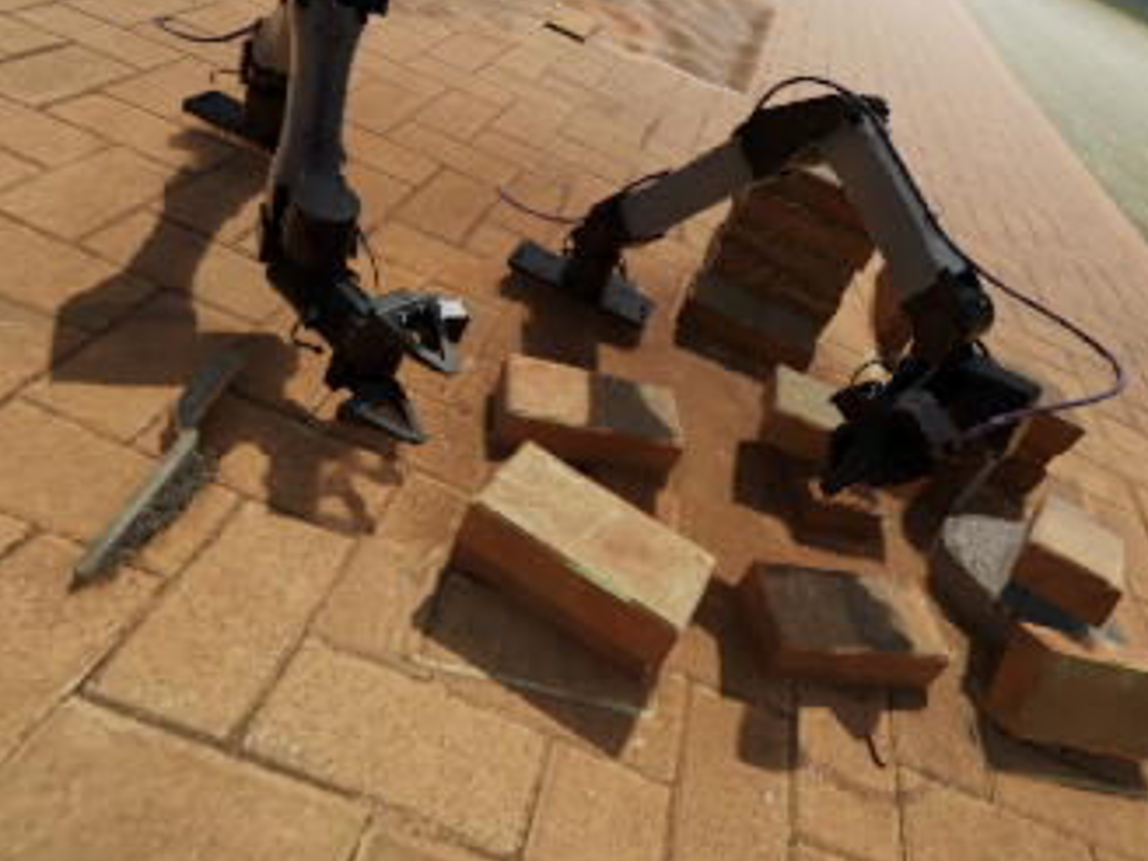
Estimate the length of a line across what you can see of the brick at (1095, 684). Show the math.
Actual span ≈ 10.6 cm
Opposite edges: (1081, 748), (1105, 640)
Apparent span = √((1105 - 1081)² + (748 - 640)²) = 111 px
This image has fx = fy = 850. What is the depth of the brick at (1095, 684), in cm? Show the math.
Depth = focal length × actual span / apparent span = 850 × 10.6 / 111 = 81.2 cm
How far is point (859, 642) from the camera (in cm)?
79.9
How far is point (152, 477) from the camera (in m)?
0.667
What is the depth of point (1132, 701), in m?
0.847
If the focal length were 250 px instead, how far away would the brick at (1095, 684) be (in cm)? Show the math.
Depth = focal length × actual span / apparent span = 250 × 10.6 / 111 = 23.9 cm
